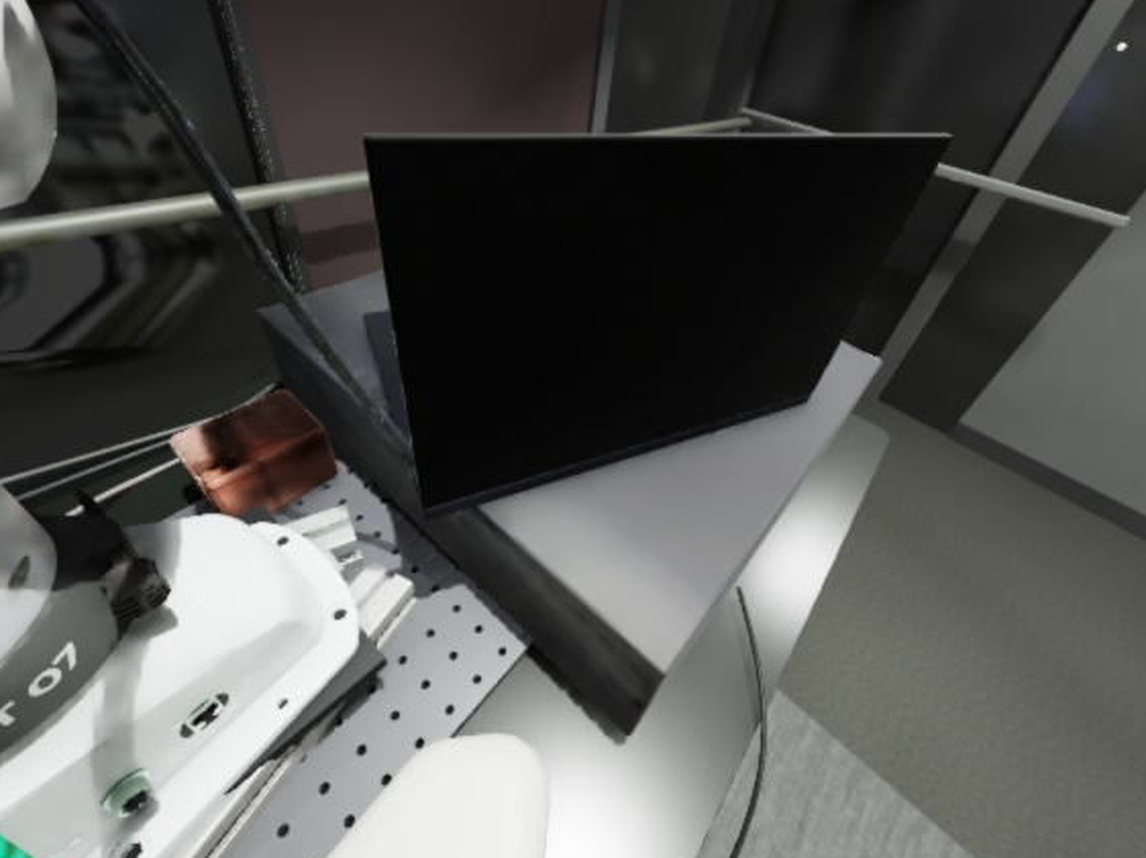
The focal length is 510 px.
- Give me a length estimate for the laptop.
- My estimate is 0.416 m.
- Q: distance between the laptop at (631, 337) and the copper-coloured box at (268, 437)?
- Approximately 0.325 m.
